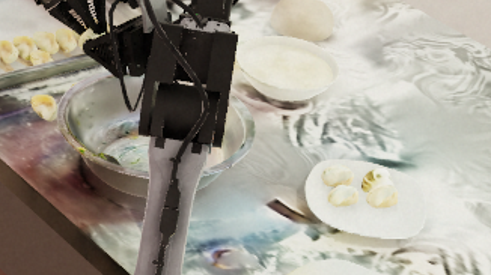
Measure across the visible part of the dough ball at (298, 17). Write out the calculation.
True size ~ 11.9 cm
Endpoints: (272, 12), (334, 24)
Size in pixels = sqrt((334 - 272)**2 + (24 - 12)**2) = 63 px
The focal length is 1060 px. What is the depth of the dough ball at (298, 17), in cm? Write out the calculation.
Depth = focal length * true size / size in pixels = 1060 * 11.9 / 63 = 200.2 cm
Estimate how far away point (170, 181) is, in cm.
110.2
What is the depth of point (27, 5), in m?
1.96
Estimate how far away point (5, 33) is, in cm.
186.5
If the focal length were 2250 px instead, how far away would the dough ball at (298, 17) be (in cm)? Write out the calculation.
Depth = focal length * true size / size in pixels = 2250 * 11.9 / 63 = 425.0 cm
